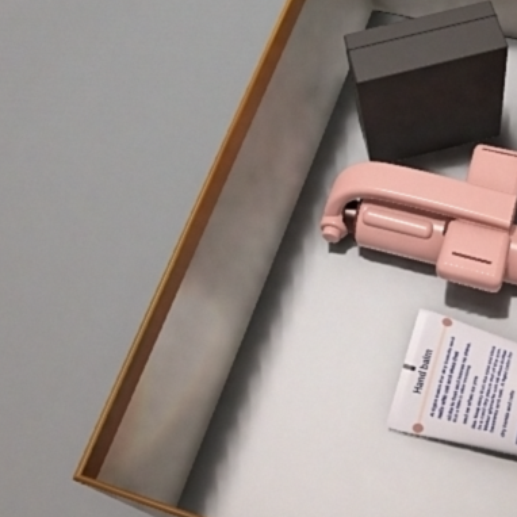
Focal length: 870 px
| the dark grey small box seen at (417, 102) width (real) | 7.1 centimeters |
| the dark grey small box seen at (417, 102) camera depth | 40.9 centimeters |
